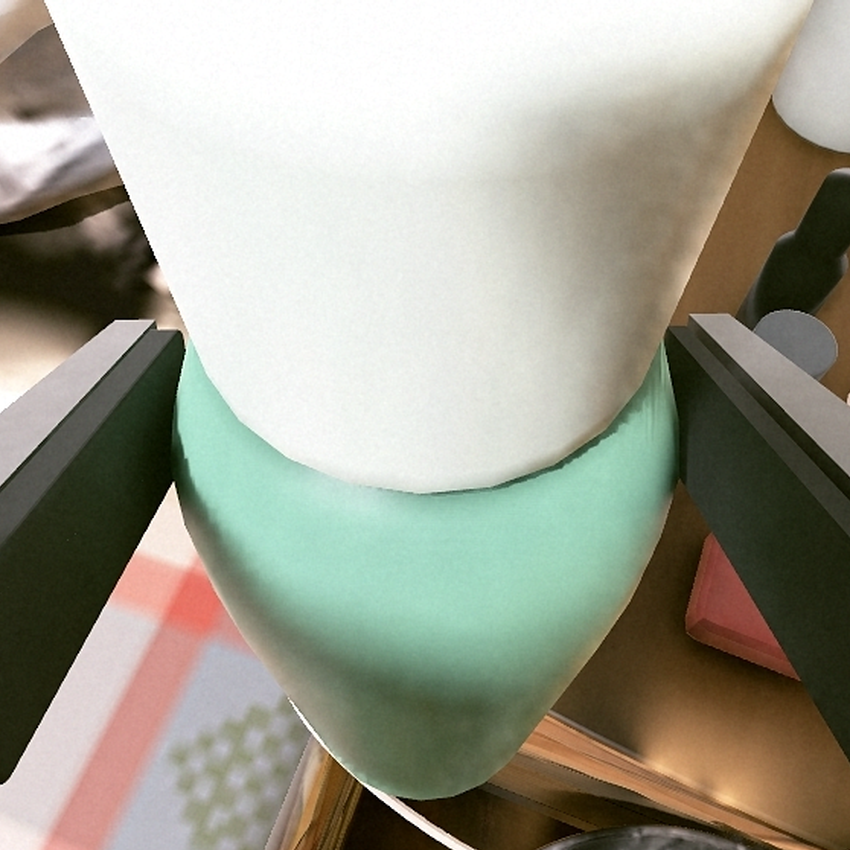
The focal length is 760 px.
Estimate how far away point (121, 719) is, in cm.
31.8
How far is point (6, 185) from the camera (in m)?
0.33
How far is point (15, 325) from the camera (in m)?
0.35
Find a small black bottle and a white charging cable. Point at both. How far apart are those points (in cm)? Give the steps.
Small black bottle: at (792, 264), depth ≈ 29.9 cm
White charging cable: at (393, 805), depth ≈ 28.7 cm
Offset across the image ≈ 25.8 cm
Depth offset = 29.9 - 28.7 = 1.2 cm
Total distance = sqrt(offset across the image^2 + depth offset^2) = sqrt(25.8^2 + 1.2^2) = 25.8 cm
